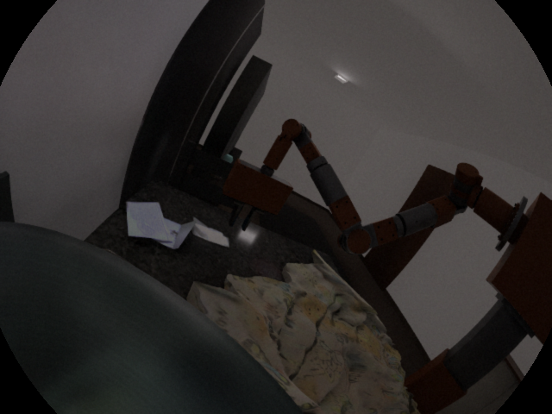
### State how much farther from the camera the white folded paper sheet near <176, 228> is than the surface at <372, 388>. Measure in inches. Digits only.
9.6

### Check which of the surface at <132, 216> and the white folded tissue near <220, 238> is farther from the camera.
white folded tissue near <220, 238>

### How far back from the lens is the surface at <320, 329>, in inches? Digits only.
17.1

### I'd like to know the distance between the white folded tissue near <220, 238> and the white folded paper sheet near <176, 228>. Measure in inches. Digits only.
5.2

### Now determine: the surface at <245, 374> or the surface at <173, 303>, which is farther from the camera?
surface at <173, 303>

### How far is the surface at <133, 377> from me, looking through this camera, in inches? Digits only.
4.2

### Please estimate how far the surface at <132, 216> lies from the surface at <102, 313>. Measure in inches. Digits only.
15.6

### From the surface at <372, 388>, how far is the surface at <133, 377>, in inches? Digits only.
16.5

